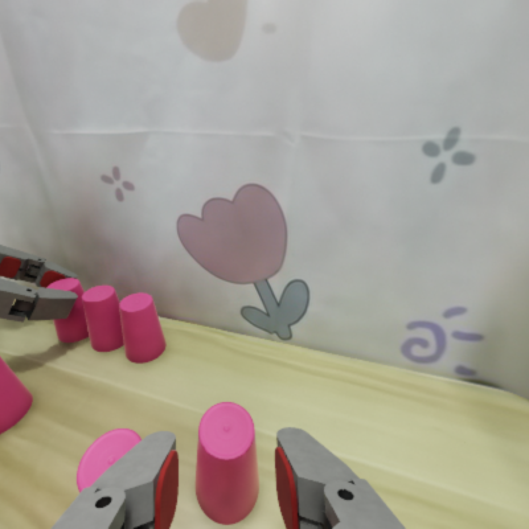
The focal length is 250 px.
| camera range to the pink cup seen at x=230, y=460 | 0.17 meters |
| required jaw opening for the pink cup seen at x=230, y=460 | 0.05 meters |
| the pink cup seen at x=230, y=460 estimated length | 0.10 meters |
